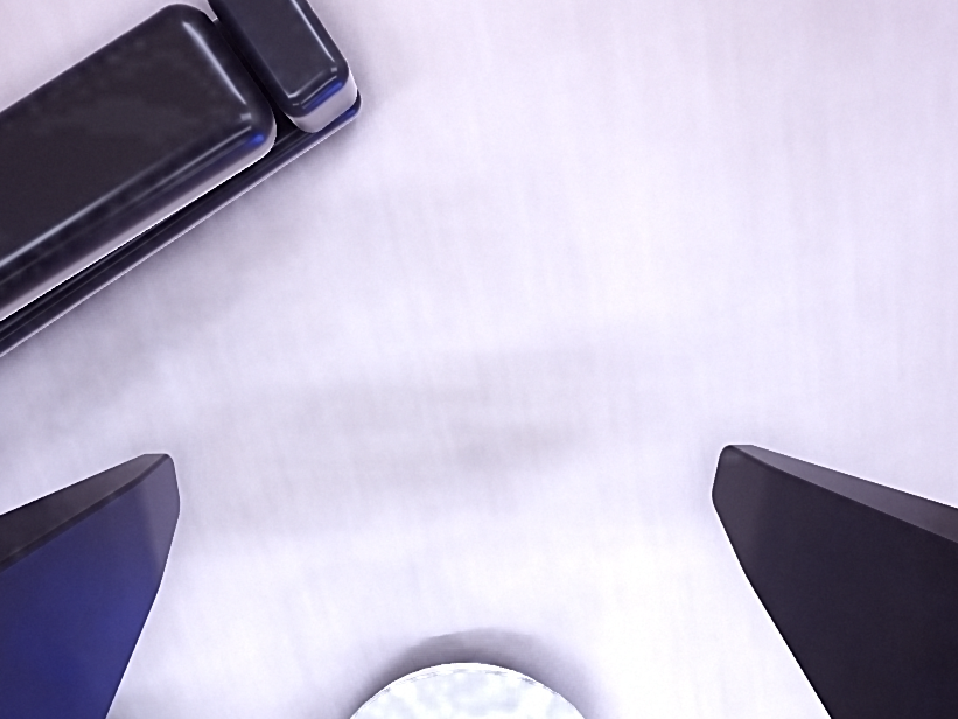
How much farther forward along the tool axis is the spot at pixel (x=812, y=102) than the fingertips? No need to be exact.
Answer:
3 cm
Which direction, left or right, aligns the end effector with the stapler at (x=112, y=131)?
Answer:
left
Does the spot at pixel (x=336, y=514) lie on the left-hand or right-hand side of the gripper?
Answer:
left
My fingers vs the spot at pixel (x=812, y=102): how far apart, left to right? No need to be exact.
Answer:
7 cm right
